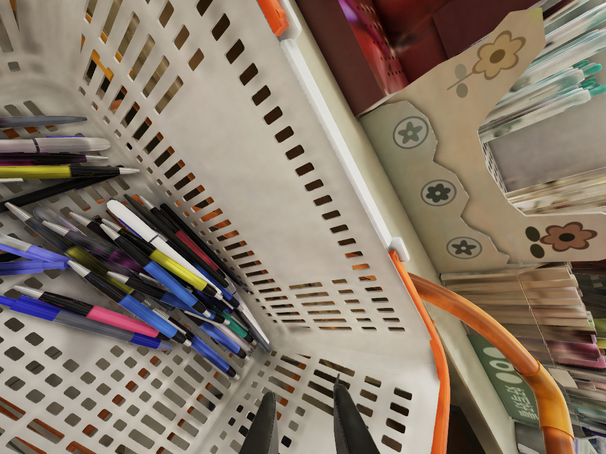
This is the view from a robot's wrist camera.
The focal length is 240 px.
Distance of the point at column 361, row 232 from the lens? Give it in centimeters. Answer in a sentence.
Seen from the camera, the point at column 361, row 232 lies at a depth of 20 centimeters.

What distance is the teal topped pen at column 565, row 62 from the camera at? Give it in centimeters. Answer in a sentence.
In camera coordinates, the teal topped pen at column 565, row 62 has a depth of 20 centimeters.

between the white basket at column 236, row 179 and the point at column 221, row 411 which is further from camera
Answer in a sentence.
Comparing the point at column 221, row 411 and the white basket at column 236, row 179, the more distant object is the point at column 221, row 411.

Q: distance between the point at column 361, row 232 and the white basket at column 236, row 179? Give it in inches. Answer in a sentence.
From the point at column 361, row 232 to the white basket at column 236, row 179 it is 5 inches.

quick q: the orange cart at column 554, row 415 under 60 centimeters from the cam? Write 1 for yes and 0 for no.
1

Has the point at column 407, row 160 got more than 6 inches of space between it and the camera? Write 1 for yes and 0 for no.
1

